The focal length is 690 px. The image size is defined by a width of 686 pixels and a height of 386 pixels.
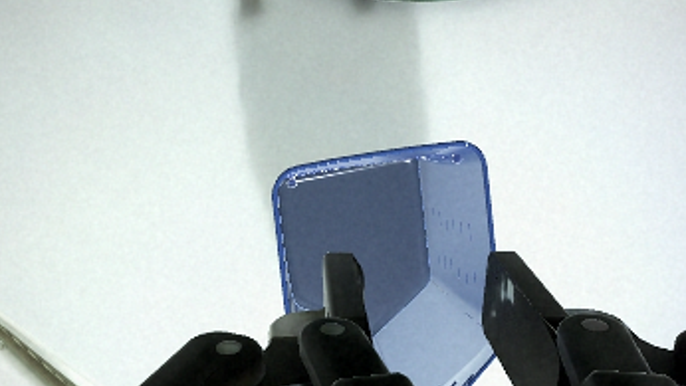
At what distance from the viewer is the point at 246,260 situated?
10.41 inches

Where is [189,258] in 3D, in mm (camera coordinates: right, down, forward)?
(-59, 25, 261)

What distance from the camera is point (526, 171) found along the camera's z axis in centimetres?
27.6

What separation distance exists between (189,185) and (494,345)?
0.138m

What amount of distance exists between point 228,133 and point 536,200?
12.4cm

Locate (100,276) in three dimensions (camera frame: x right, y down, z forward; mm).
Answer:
(-93, 32, 257)

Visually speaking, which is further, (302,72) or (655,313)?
(655,313)

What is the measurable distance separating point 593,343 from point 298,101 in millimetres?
162

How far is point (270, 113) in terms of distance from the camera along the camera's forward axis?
25.7cm

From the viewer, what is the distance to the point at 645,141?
0.282m

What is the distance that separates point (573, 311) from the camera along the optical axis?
5.58 inches

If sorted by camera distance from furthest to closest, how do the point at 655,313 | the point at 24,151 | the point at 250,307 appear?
the point at 655,313 → the point at 250,307 → the point at 24,151

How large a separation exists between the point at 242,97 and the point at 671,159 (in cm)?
17.2

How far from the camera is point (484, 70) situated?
0.267m

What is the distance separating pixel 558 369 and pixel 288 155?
0.508ft

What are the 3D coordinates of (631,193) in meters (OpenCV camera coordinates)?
(0.115, 0.000, 0.285)

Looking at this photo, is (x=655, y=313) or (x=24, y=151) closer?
(x=24, y=151)

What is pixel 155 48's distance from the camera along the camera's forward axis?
24.7cm

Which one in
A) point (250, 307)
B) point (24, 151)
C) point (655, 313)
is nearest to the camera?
point (24, 151)

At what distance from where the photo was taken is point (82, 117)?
0.247 m

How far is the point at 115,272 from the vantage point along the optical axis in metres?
0.258

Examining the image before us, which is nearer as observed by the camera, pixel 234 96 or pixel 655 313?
pixel 234 96

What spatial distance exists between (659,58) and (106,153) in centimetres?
21.4
